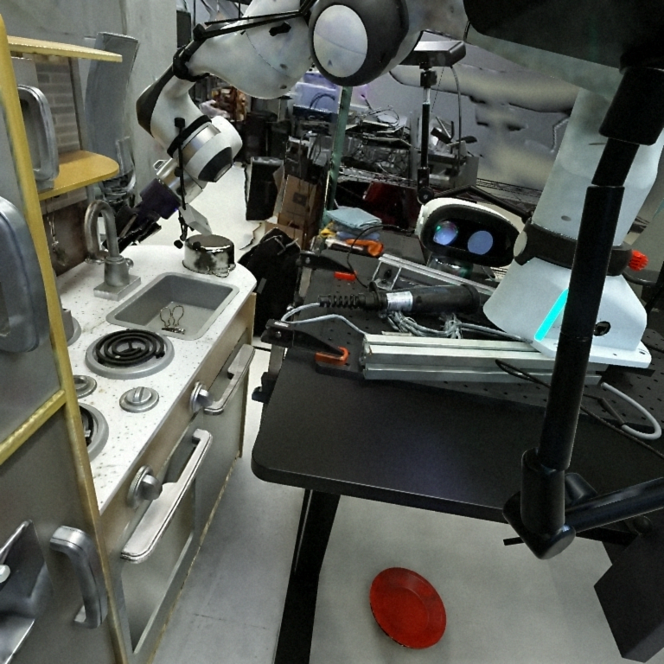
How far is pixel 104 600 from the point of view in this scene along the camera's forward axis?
17.99 inches

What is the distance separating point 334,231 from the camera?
1.72 meters

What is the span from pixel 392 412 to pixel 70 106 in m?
0.82

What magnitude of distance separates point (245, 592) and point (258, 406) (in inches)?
24.46

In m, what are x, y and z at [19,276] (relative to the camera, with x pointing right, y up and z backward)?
(-0.188, 0.033, -0.253)

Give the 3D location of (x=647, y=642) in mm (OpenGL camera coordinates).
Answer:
(263, -260, -352)

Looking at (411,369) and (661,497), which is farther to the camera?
(411,369)

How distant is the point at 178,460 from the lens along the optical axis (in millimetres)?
707

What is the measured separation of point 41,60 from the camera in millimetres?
708

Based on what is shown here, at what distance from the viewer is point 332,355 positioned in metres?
0.52

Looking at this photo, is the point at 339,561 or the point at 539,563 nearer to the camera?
the point at 339,561

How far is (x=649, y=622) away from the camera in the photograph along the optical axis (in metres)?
0.35

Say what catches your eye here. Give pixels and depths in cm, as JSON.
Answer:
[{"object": "faucet", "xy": [114, 275], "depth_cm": 84.4}, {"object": "sink basin", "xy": [174, 285], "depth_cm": 98.9}, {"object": "black cylinder", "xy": [468, 298], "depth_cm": 64.2}, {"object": "grey cable", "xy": [424, 332], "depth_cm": 58.7}, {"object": "red plate", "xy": [392, 595], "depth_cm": 97.8}, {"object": "white vr headset", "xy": [491, 243], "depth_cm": 79.3}]

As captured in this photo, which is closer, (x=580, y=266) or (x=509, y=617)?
(x=580, y=266)

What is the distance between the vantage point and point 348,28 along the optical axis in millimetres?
467

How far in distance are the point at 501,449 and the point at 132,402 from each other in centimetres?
48.8

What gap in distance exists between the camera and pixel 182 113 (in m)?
0.74

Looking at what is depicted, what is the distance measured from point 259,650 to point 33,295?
2.965ft
